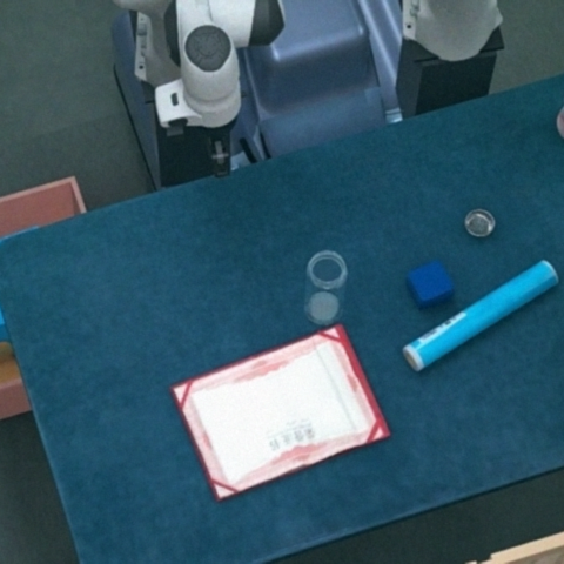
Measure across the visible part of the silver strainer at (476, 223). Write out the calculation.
True size ≈ 5.2 cm
Opposite edges: (465, 223), (494, 223)
Size in the image = 494 - 465 = 29 px
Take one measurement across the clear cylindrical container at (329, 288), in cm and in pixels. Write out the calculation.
True size ≈ 6.7 cm
Opposite edges: (305, 286), (345, 290)
Size in the image = sqrt((345 - 305)^2 + (290 - 286)^2) = 40 px
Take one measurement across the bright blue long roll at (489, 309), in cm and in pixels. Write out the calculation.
True size ≈ 30.1 cm
Opposite edges: (407, 361), (554, 269)
Size in the image = sqrt((554 - 407)^2 + (361 - 269)^2) = 173 px
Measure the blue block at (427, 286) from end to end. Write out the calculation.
True size ≈ 7.5 cm
Opposite edges: (410, 294), (448, 277)
Size in the image = sqrt((448 - 410)^2 + (294 - 277)^2) = 42 px
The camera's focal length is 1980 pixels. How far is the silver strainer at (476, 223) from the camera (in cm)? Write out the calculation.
Depth = focal length * true size / size in the image = 1980 * 5.2 / 29 = 355.0 cm
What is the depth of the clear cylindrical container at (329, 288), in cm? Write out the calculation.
Depth = focal length * true size / size in the image = 1980 * 6.7 / 40 = 331.6 cm
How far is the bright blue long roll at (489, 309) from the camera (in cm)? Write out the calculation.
Depth = focal length * true size / size in the image = 1980 * 30.1 / 173 = 344.5 cm
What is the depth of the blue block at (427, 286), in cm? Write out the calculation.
Depth = focal length * true size / size in the image = 1980 * 7.5 / 42 = 353.6 cm
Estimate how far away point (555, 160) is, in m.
3.553
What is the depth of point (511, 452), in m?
3.335
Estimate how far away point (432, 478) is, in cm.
331.7
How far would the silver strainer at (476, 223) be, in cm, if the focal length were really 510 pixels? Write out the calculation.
Depth = focal length * true size / size in the image = 510 * 5.2 / 29 = 91.4 cm
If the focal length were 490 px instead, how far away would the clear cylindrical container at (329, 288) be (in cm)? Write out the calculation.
Depth = focal length * true size / size in the image = 490 * 6.7 / 40 = 82.1 cm
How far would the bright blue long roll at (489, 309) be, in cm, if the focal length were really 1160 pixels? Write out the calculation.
Depth = focal length * true size / size in the image = 1160 * 30.1 / 173 = 201.8 cm
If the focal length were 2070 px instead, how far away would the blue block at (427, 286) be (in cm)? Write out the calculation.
Depth = focal length * true size / size in the image = 2070 * 7.5 / 42 = 369.6 cm
